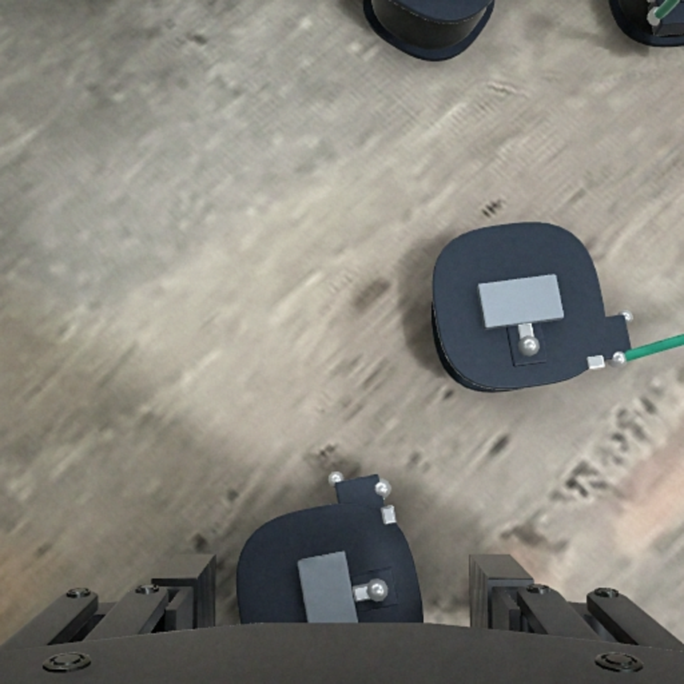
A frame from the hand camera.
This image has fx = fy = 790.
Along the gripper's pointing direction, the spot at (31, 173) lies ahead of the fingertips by 35 millimeters.
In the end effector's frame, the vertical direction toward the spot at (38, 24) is up.
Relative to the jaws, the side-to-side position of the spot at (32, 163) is 75 millimeters left.
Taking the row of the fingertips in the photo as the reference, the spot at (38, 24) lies above it.
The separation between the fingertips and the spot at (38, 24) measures 159 millimeters.
